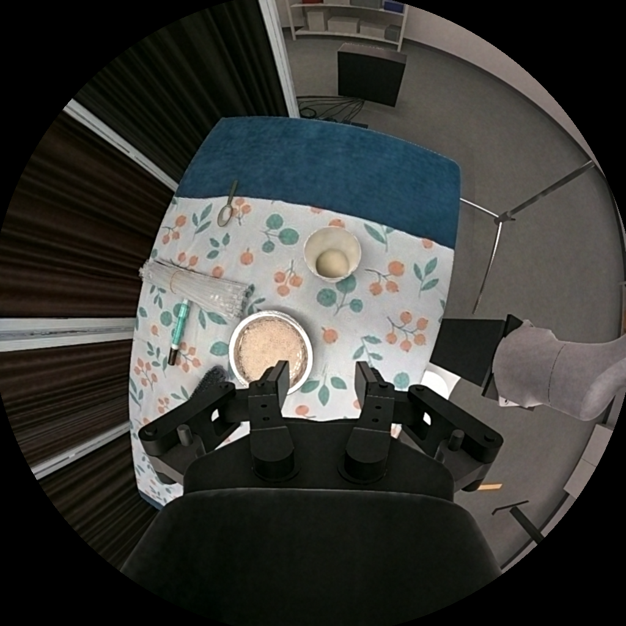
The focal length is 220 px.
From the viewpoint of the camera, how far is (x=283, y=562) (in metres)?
0.012

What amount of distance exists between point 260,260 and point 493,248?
3.622 feet

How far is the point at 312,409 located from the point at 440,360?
1.296 feet

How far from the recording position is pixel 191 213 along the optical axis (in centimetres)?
37.7

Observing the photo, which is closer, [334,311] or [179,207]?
[334,311]

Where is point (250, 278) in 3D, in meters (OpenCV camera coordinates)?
(-0.107, -0.059, 0.366)

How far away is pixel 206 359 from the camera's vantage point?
1.222 feet

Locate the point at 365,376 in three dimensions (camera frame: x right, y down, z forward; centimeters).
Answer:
(3.0, 3.6, 12.2)

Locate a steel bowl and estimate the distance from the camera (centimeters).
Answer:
(301, 376), 32.0 centimeters

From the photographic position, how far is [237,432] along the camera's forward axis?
0.365 metres

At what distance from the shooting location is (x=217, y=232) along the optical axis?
372mm

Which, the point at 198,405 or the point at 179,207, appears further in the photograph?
the point at 179,207

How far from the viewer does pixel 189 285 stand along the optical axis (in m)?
0.336

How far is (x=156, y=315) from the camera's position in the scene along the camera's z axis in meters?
0.383

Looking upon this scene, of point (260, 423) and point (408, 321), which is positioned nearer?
point (260, 423)

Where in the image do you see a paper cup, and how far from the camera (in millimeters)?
[329,243], 320 millimeters

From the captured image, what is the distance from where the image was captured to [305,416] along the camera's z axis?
35.6 centimetres

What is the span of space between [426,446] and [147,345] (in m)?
0.511

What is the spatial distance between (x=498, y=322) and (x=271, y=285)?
44.9 cm
